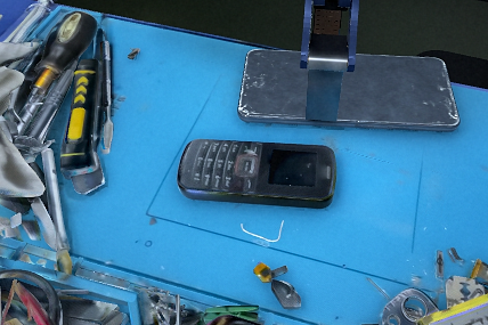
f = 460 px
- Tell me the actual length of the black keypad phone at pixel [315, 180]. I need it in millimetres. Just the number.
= 102
